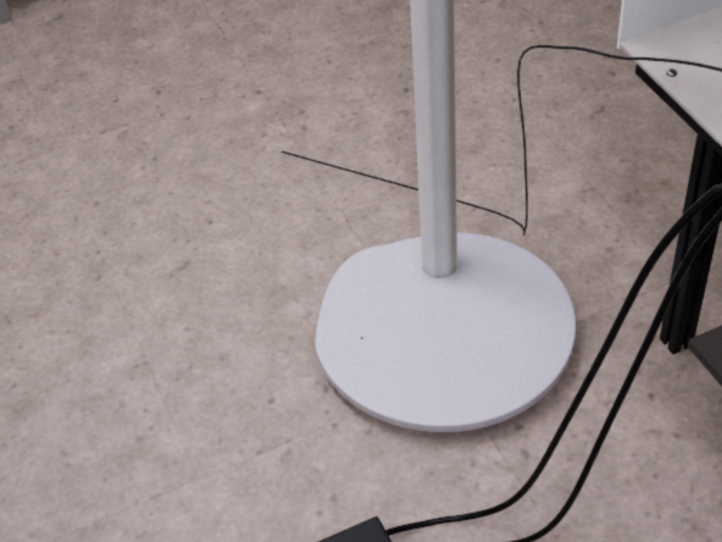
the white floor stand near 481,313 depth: 6.7 feet
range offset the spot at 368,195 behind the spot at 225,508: 1.5 feet
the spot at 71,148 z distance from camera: 8.1 feet
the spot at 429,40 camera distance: 5.6 feet
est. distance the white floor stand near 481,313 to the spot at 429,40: 1.7 feet
